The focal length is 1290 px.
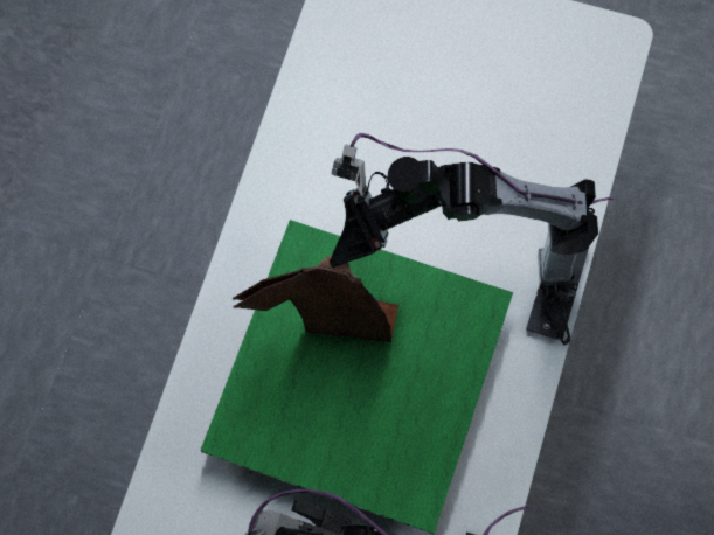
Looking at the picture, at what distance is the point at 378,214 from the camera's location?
6.734 feet

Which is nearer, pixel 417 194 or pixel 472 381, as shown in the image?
pixel 417 194

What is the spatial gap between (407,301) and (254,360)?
1.025ft

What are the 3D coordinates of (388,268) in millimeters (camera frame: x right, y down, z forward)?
(61, 1, 2501)

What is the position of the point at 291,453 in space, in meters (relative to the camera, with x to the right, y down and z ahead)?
(-0.121, 0.345, 2.395)

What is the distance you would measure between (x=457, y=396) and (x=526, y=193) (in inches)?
20.40

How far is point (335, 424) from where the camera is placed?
2.41 meters

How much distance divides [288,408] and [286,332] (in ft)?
0.48

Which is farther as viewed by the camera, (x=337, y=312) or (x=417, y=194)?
(x=337, y=312)

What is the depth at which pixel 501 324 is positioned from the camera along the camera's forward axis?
2.46 m

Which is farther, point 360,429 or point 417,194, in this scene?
point 360,429

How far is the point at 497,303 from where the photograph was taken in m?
2.48

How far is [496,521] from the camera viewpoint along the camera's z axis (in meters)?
2.30

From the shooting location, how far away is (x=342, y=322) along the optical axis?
240.7cm

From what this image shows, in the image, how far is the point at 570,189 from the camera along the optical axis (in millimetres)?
2117

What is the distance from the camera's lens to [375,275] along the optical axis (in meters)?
2.50

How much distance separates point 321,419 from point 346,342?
15.5 cm
